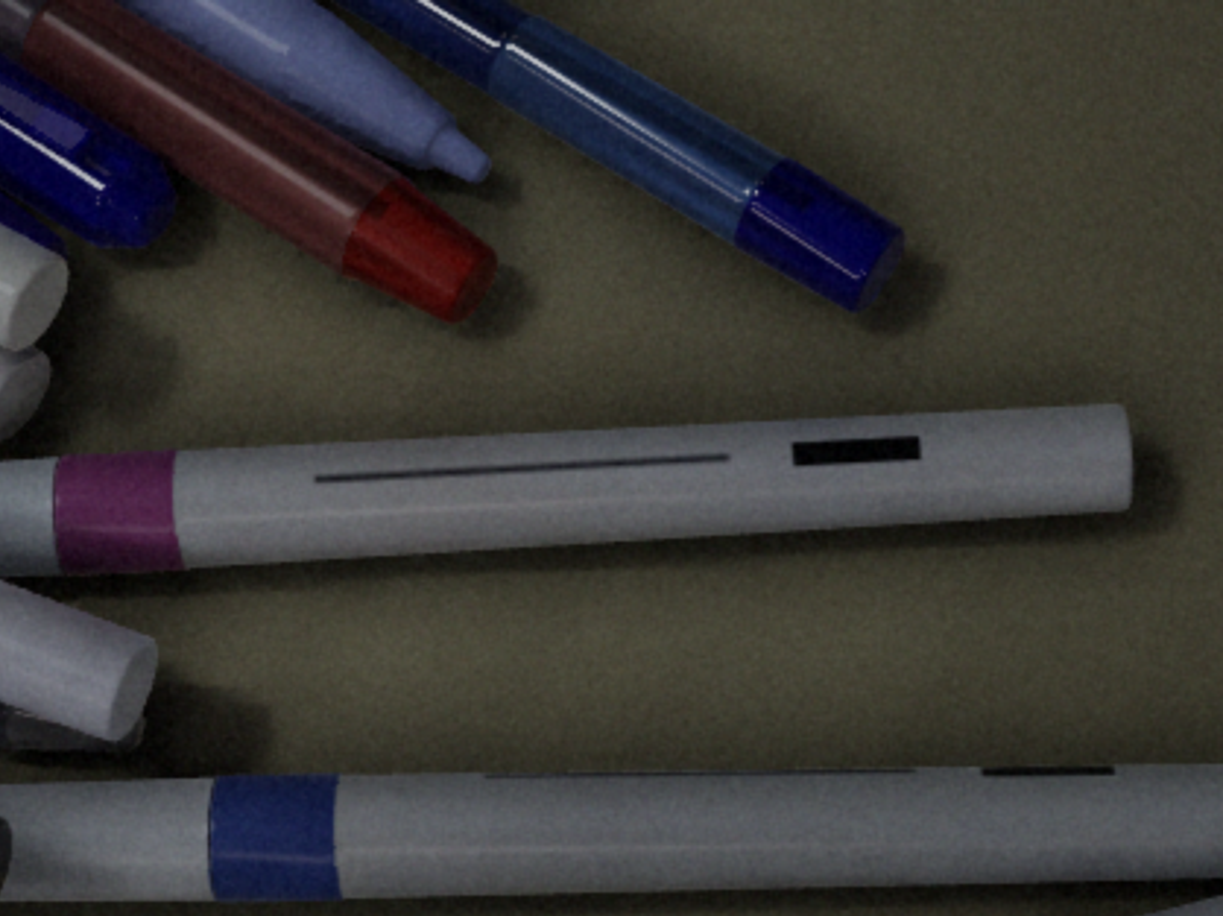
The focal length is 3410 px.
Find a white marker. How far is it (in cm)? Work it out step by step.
Location: (1002, 841)
Endpoints: (770, 769), (771, 889)
Apparent size = √((771 − 770)² + (889 − 769)²) = 120 px
Real size ≈ 1.1 cm
Distance = focal length × real size ÷ apparent size = 3410 × 1.1 ÷ 120 = 31.3 cm
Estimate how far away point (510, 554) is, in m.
0.350
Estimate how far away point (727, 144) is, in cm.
35.5
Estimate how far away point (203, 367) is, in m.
0.361
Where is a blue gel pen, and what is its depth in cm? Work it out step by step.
Location: (516, 57)
Endpoints: (596, 162), (646, 79)
Apparent size = √((646 − 596)² + (162 − 79)²) = 97 px
Real size ≈ 1.0 cm
Distance = focal length × real size ÷ apparent size = 3410 × 1.0 ÷ 97 = 35.2 cm
